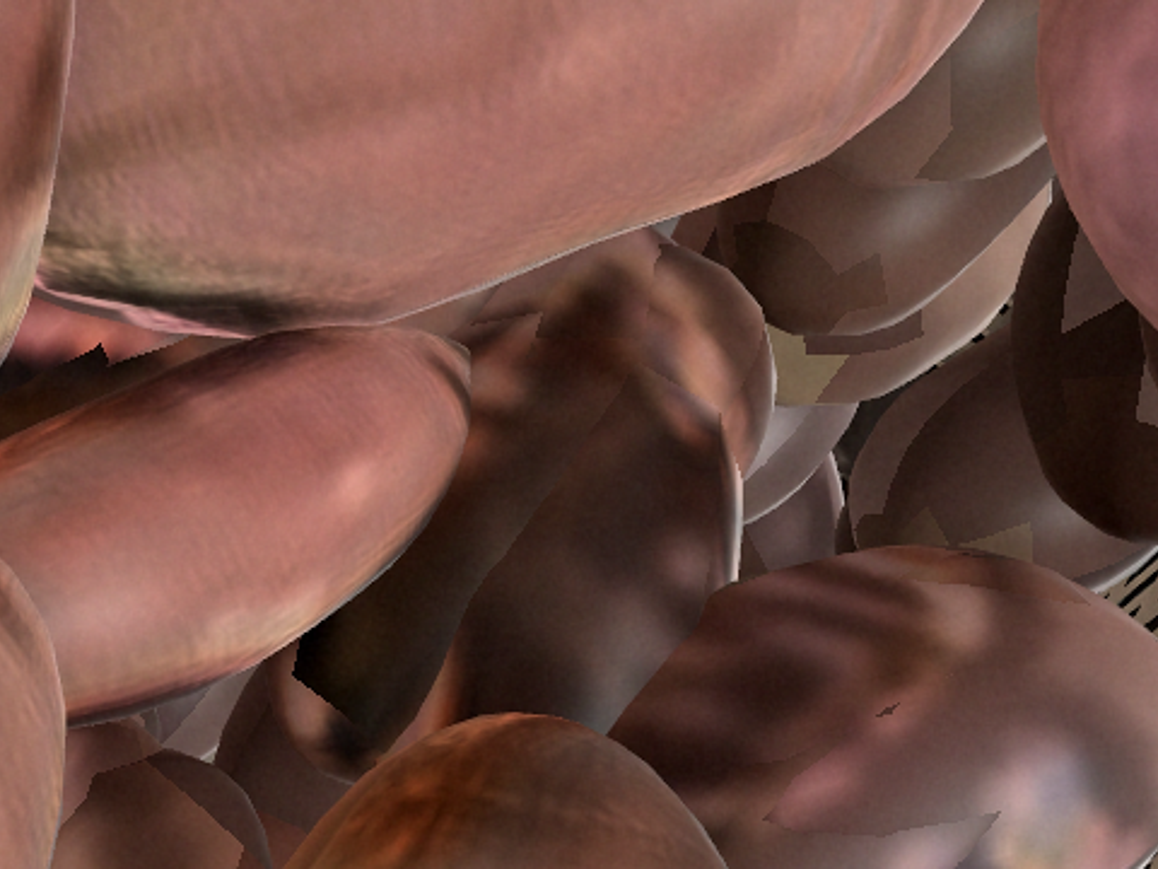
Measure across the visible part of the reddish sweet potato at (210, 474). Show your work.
True size ≈ 3.4 cm
Opposite edges: (164, 371), (287, 644)
Apparent size = sqrt((287 - 164)^2 + (644 - 371)^2) = 299 px
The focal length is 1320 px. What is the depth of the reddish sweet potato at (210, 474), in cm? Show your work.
Depth = focal length * true size / apparent size = 1320 * 3.4 / 299 = 15.0 cm
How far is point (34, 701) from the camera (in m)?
0.104
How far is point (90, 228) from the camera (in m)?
0.153
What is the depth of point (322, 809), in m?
0.210
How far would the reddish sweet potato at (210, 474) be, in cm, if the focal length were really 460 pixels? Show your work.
Depth = focal length * true size / apparent size = 460 * 3.4 / 299 = 5.2 cm
